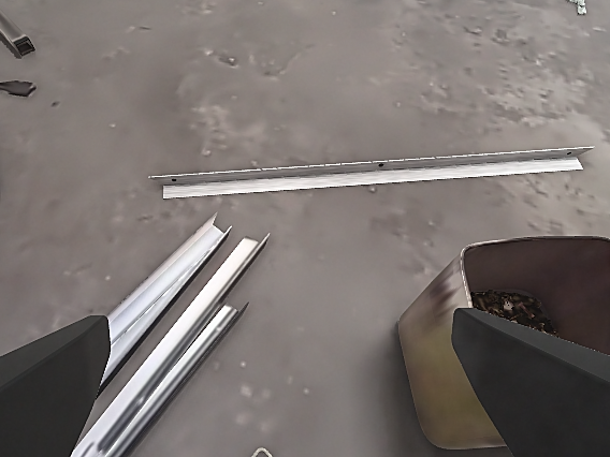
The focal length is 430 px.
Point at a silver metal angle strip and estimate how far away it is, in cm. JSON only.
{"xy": [465, 164], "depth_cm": 50.0}
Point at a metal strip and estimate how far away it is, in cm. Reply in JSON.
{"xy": [130, 440], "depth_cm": 35.4}
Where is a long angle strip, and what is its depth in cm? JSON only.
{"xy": [140, 381], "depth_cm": 37.7}
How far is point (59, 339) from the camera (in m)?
0.087
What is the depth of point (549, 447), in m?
0.077
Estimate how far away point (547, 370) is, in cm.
7.7
